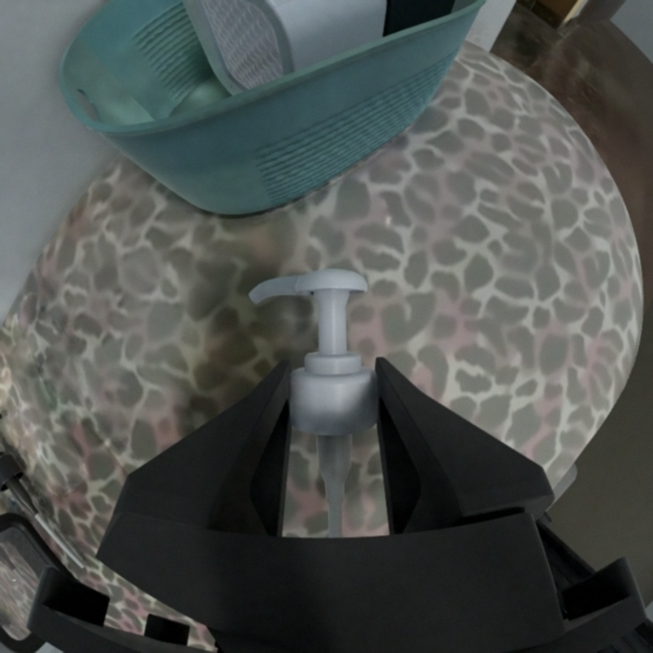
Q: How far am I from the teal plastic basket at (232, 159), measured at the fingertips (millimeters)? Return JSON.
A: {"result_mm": 86}
